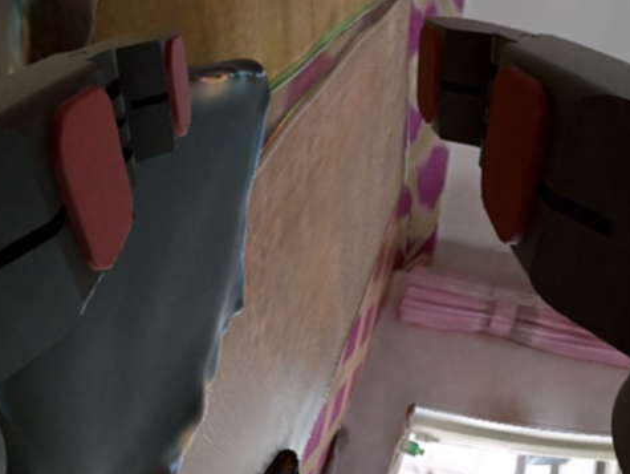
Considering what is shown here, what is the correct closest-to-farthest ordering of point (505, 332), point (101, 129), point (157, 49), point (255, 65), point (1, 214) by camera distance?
point (1, 214) → point (101, 129) → point (157, 49) → point (255, 65) → point (505, 332)

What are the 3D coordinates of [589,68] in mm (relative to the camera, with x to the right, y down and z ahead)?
(52, -30, 62)

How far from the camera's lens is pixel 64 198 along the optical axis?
6.3 centimetres

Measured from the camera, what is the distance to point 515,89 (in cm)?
7.0

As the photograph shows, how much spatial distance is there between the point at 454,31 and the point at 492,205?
0.202 ft

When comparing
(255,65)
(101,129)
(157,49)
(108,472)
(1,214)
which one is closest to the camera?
(1,214)

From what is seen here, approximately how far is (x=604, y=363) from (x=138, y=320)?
1.866 meters

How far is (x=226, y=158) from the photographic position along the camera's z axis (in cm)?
26.0

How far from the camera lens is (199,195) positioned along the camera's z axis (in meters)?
0.240

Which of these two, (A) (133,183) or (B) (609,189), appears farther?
(A) (133,183)

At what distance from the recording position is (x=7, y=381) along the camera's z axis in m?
0.099

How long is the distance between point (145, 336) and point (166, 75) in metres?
0.147

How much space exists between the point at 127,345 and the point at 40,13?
0.157 meters

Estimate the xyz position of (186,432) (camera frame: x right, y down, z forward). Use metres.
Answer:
(-0.092, 0.142, 0.274)

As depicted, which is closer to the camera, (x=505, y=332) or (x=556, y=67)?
(x=556, y=67)

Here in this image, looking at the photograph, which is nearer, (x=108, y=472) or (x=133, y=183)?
(x=133, y=183)

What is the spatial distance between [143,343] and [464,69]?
20.2 cm

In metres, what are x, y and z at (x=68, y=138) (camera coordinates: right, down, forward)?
(-0.042, -0.016, 0.061)

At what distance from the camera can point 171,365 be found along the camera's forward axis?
26.0 centimetres

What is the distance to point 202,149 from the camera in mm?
220

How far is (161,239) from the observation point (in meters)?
0.206

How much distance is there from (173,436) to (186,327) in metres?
0.078

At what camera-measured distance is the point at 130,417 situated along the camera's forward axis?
0.670ft
